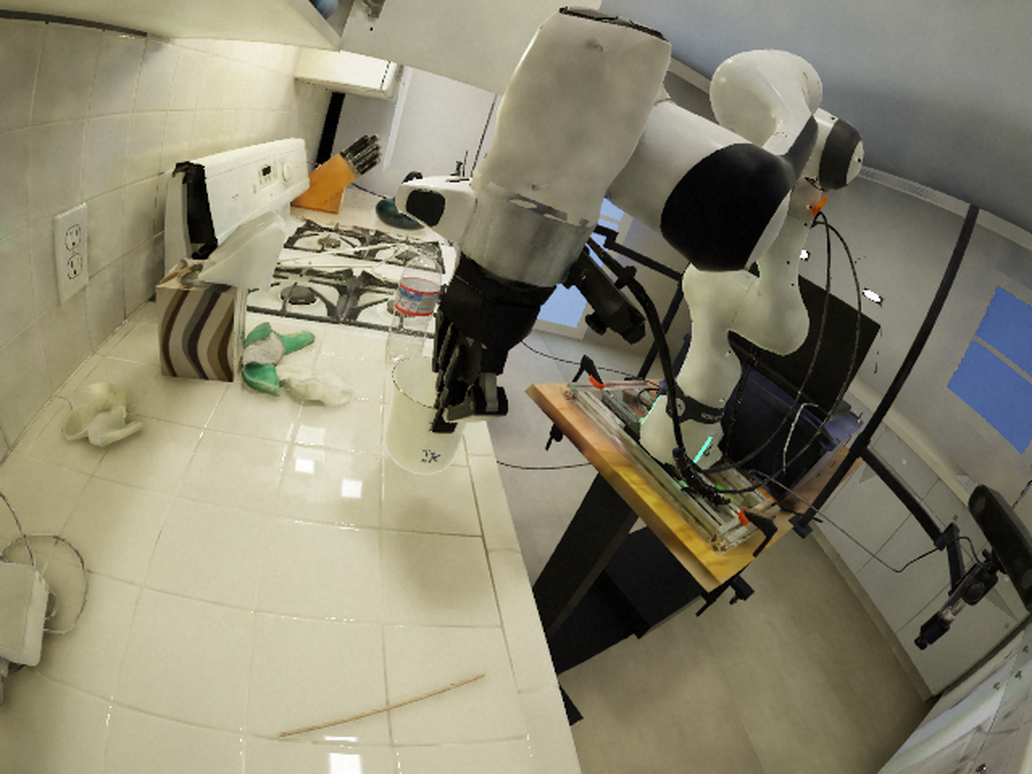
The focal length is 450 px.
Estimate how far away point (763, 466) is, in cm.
94.6
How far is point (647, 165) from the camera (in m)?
0.257
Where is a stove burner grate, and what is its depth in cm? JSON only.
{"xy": [332, 308], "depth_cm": 76.7}
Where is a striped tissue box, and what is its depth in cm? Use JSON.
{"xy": [187, 318], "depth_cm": 45.3}
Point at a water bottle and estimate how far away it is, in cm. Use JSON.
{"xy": [407, 315], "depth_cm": 65.5}
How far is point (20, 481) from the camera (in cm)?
25.0
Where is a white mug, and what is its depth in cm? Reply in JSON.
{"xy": [428, 449], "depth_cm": 41.9}
